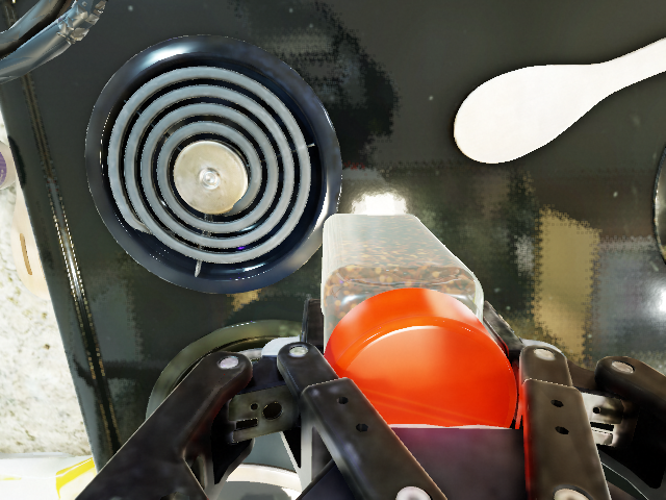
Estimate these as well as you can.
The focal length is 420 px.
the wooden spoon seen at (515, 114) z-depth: 29.4 cm
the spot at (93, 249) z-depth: 32.9 cm
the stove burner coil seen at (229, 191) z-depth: 30.5 cm
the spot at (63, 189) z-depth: 31.6 cm
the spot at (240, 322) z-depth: 34.7 cm
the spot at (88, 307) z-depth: 34.4 cm
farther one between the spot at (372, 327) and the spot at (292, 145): The spot at (292, 145)
